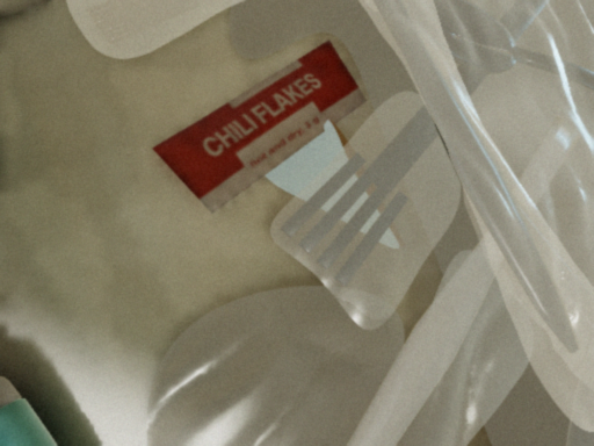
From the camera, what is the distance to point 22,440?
6.8cm

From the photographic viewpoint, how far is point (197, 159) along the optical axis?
107 mm

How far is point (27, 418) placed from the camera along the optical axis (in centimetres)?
7.1

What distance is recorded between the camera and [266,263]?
0.343 feet

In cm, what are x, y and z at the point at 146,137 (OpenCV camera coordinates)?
(-4.2, -2.4, 10.7)

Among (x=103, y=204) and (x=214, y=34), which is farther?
(x=214, y=34)

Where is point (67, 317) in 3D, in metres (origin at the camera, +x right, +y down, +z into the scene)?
(-0.054, 0.022, 0.090)

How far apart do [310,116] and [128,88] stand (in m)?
0.053

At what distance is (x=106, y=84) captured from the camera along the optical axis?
0.355ft

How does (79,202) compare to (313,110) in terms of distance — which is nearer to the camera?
(79,202)

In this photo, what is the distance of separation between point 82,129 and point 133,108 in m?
0.014

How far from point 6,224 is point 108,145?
0.100ft

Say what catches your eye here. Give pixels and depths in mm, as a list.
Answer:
- red spice packet [301,106]: 117 mm

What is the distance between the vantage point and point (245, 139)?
0.110m

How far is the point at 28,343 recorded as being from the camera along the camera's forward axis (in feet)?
0.285

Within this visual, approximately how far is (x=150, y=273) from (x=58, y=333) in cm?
2.4

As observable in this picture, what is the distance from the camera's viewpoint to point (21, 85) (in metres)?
0.103
